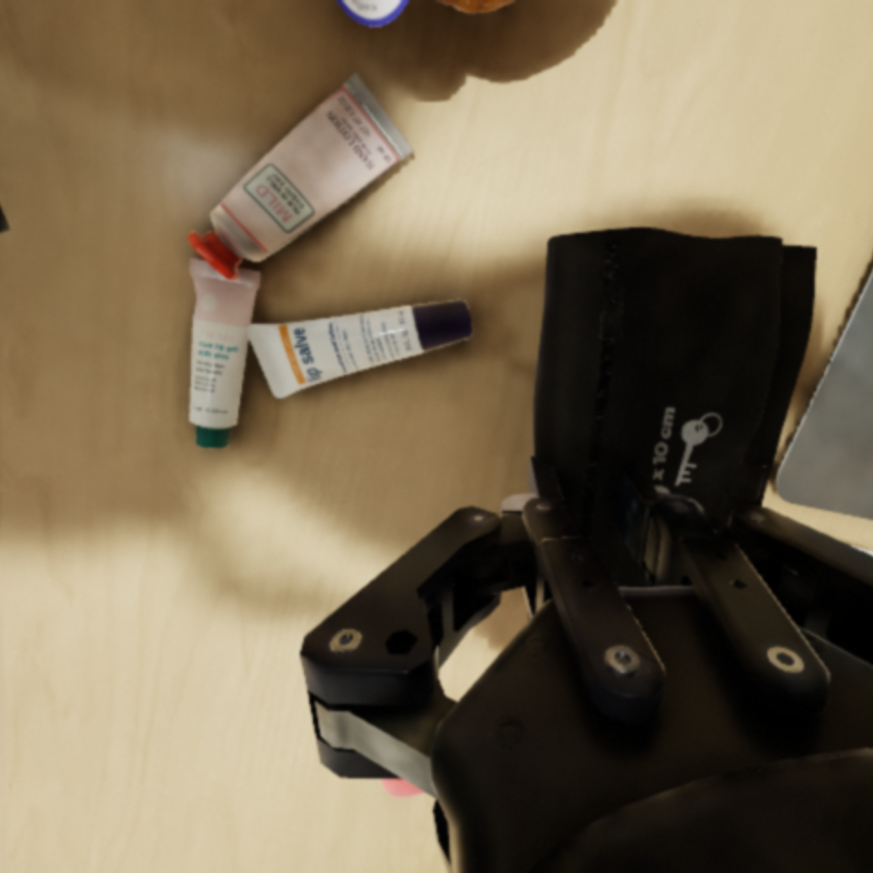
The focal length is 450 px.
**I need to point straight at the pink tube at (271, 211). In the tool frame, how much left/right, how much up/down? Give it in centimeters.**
10.7 centimeters to the left; 9.4 centimeters up

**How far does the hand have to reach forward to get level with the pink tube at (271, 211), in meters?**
about 0.017 meters

